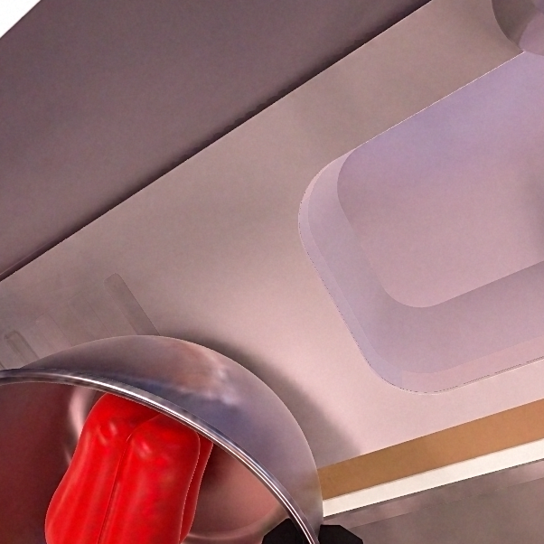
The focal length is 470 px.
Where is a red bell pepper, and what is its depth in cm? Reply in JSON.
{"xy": [122, 461], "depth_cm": 12.4}
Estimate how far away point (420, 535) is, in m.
0.561
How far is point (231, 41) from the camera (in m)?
0.071
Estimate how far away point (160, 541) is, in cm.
13.1
